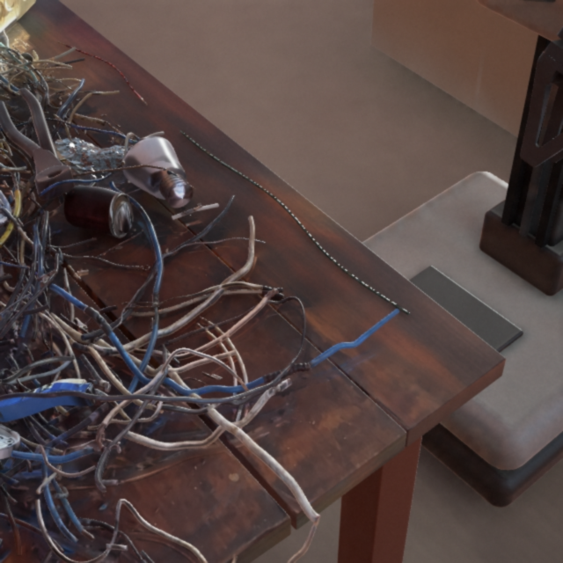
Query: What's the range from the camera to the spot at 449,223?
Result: Estimated at 174.3cm.
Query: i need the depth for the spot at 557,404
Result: 147.0cm, roughly.
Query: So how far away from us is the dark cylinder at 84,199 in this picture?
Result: 88.2cm from the camera.
